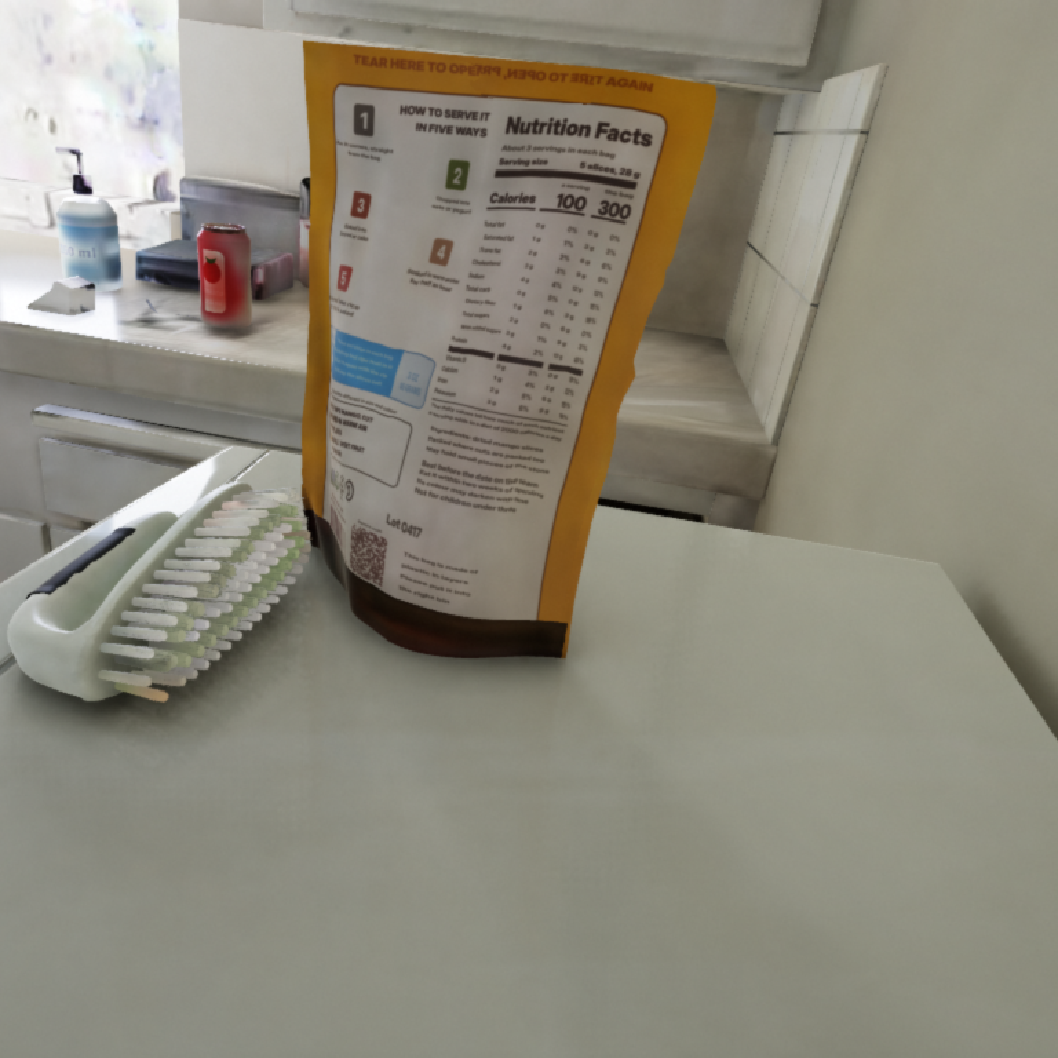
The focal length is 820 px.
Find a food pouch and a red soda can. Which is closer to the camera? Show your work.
Food pouch: pixel (434, 262), depth ≈ 28.0 cm
Red soda can: pixel (218, 240), depth ≈ 100.8 cm
Depths: 28.0 < 100.8
Closer: food pouch
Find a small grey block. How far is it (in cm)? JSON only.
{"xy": [73, 295], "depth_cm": 101.5}
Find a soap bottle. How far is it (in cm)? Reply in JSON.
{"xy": [99, 240], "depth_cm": 113.0}
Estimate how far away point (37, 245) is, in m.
1.404
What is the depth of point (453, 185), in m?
0.275
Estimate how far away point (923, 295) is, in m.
0.542
